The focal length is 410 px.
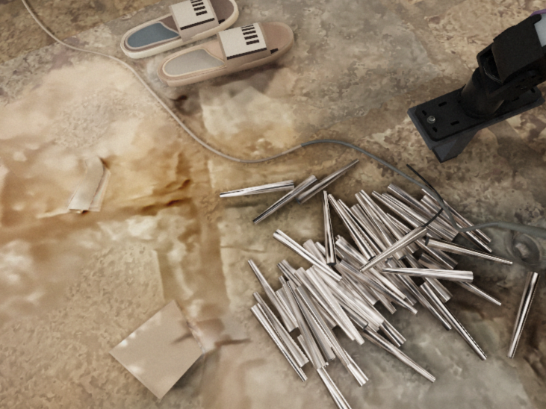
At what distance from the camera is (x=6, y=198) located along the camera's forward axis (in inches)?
36.79

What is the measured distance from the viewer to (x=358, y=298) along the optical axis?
2.428 feet

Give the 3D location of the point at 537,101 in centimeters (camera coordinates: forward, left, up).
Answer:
(67.8, -44.2, 17.2)

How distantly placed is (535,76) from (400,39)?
475 mm

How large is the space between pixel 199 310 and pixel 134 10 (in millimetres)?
815

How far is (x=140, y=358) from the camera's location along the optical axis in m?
0.754

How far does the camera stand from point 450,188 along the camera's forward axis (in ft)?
2.710

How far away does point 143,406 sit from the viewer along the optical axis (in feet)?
2.419

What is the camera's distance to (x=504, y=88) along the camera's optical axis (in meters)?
0.577

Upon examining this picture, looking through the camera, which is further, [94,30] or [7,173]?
[94,30]

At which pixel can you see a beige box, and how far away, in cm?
(173, 350), 76.0 cm

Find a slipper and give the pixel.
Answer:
(139, 42)

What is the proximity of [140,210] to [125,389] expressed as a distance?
13.90 inches

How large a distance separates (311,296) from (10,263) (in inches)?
25.41

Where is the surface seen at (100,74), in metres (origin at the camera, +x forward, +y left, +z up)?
(1.027, 0.435, 0.329)

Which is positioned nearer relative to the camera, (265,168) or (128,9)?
(265,168)

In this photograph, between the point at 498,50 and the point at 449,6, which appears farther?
the point at 449,6

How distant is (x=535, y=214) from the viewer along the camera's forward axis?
0.791m

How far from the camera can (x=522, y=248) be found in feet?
2.666

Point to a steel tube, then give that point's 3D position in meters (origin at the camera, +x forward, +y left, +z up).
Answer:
(314, 188), at (0.838, -0.086, 0.033)

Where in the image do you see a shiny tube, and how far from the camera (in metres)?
[307, 339], 0.722 metres
